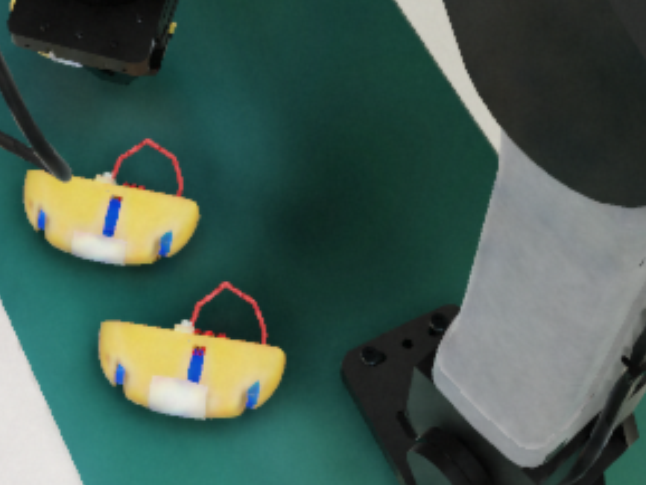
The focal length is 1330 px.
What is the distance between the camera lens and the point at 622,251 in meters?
0.351

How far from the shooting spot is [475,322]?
1.498 feet

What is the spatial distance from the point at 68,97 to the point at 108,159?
0.148 ft

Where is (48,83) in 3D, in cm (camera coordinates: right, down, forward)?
(-15.0, -8.6, 71.6)

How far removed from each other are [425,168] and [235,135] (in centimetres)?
10.3

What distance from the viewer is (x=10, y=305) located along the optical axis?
660 millimetres

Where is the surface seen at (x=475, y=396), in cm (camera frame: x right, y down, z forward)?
(5.4, 5.4, 48.0)

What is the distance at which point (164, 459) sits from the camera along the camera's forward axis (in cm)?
63.3

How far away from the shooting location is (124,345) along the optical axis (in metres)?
0.626

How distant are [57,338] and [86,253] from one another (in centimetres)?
4.4

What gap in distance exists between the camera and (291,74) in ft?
2.393

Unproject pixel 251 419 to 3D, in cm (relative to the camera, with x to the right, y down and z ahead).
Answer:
(-3.5, 8.4, 64.5)

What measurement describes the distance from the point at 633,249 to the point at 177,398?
32.1 centimetres

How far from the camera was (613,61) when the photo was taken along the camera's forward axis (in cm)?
26.8

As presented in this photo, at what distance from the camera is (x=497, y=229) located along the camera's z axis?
1.319ft

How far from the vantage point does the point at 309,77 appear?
0.730m
